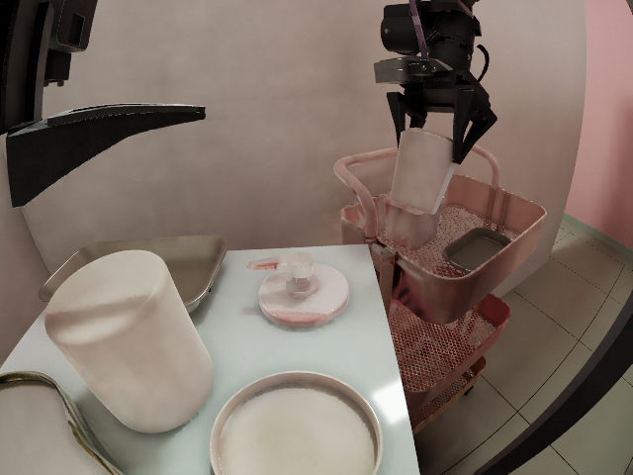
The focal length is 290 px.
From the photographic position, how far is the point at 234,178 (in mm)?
525

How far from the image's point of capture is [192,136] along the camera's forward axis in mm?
456

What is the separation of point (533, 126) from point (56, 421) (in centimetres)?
138.6

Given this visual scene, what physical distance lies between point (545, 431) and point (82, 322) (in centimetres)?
72.3

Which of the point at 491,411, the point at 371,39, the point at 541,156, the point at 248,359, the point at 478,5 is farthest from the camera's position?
the point at 541,156

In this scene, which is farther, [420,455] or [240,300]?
[420,455]

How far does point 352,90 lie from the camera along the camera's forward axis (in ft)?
1.768

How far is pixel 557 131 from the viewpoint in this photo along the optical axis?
0.968 metres

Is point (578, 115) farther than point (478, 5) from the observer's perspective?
Yes

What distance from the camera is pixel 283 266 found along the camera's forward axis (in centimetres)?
21.4

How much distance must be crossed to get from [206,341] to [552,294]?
1.846m

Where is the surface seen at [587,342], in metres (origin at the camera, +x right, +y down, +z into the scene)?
(1.365, 0.532, 0.949)

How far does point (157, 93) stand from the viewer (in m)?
0.397

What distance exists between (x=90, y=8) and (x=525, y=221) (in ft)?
2.635

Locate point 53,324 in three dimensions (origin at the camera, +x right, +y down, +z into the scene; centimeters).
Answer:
(-12.7, 4.2, 9.6)

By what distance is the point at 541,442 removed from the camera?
374 mm

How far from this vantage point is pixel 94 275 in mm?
131
